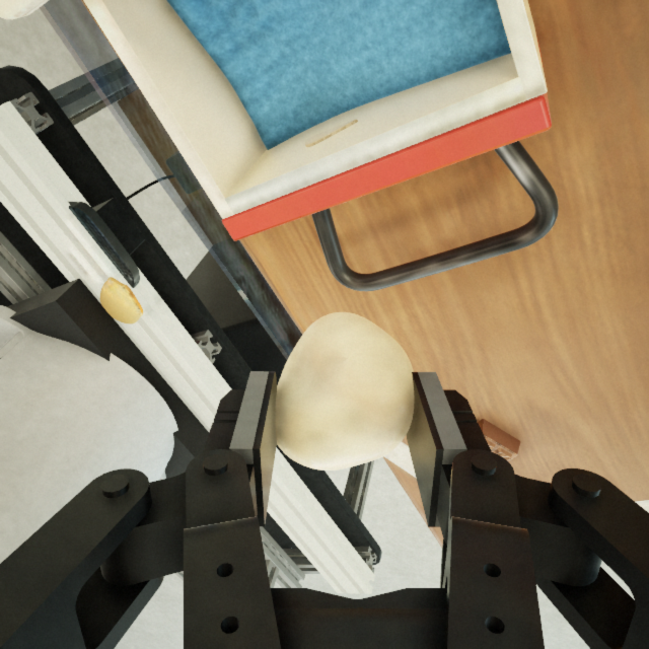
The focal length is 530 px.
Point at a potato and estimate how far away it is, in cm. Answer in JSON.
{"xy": [351, 358], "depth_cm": 13.4}
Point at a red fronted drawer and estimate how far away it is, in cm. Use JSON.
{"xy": [426, 111], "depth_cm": 15.5}
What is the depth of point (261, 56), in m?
0.199
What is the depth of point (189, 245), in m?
1.170
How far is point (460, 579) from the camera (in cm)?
7.7
